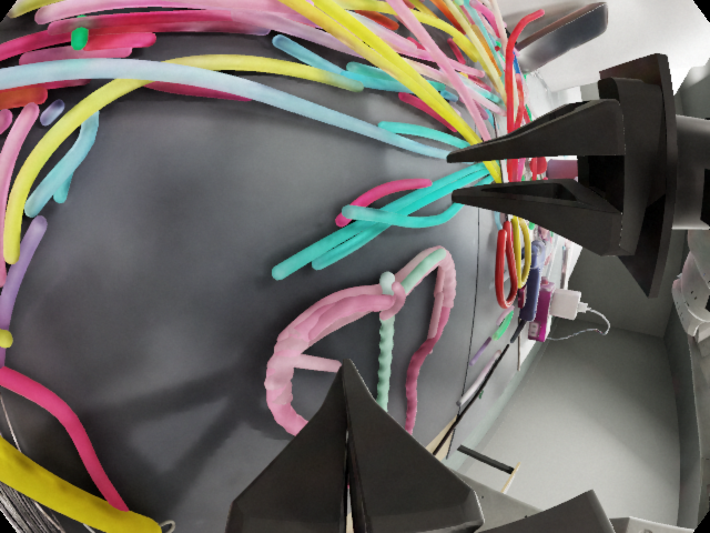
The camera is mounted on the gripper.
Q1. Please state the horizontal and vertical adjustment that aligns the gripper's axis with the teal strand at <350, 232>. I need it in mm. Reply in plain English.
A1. About 3 millimeters to the right and 42 millimeters up.

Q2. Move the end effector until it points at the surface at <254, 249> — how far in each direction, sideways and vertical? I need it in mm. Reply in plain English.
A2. Just 35 millimeters to the left and 44 millimeters up.

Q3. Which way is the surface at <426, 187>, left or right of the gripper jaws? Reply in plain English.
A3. Right for the surface at <426, 187>.

